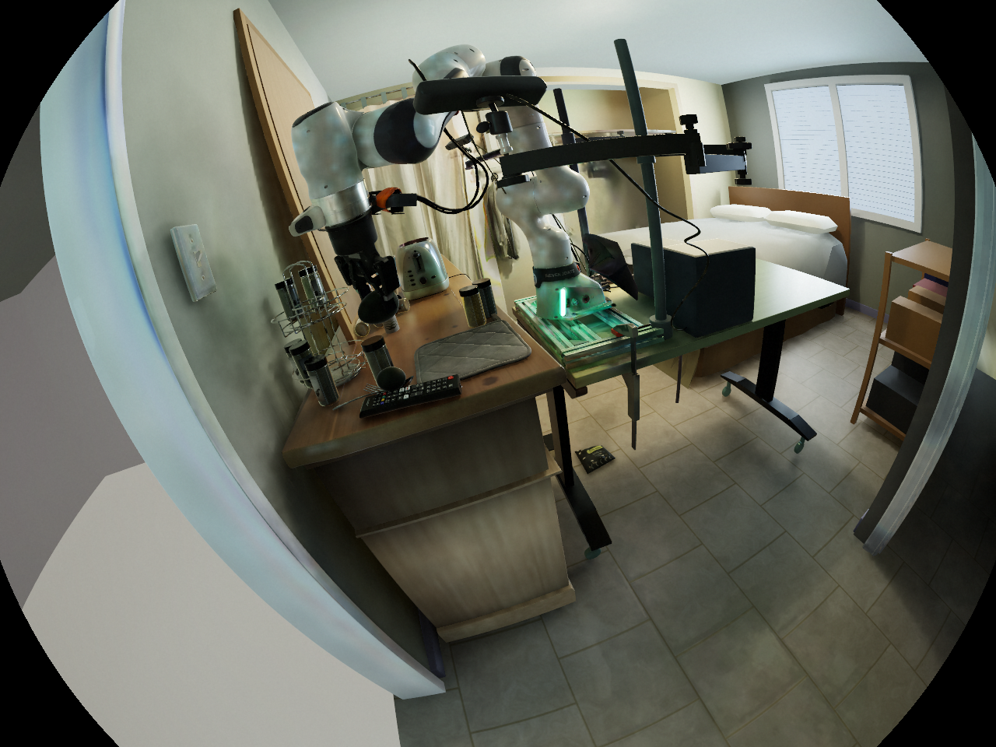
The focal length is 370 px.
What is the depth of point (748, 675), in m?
0.608
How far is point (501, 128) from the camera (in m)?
0.356
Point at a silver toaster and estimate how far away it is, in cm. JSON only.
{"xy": [428, 261], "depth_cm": 114.7}
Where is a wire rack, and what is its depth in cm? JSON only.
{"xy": [337, 372], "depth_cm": 76.1}
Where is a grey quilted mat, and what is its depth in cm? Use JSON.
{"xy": [429, 362], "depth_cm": 69.8}
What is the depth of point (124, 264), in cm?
24.0
